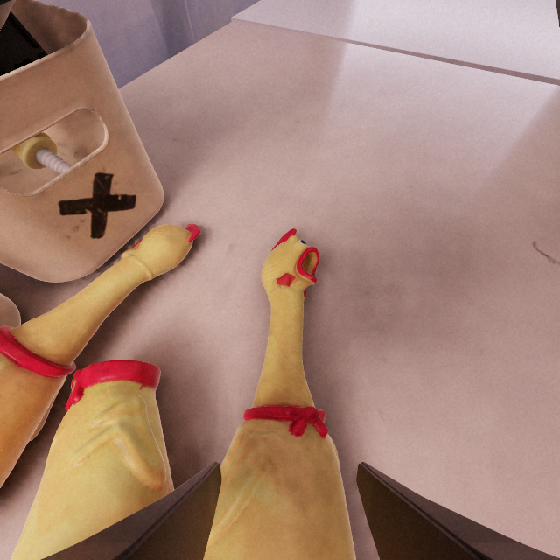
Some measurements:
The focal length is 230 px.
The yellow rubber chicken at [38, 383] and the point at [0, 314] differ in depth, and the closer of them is the yellow rubber chicken at [38, 383].
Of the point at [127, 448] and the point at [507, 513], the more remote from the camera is the point at [507, 513].
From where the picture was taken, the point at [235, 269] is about two hundred thirty-five millimetres away.
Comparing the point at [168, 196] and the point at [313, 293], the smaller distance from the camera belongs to the point at [313, 293].
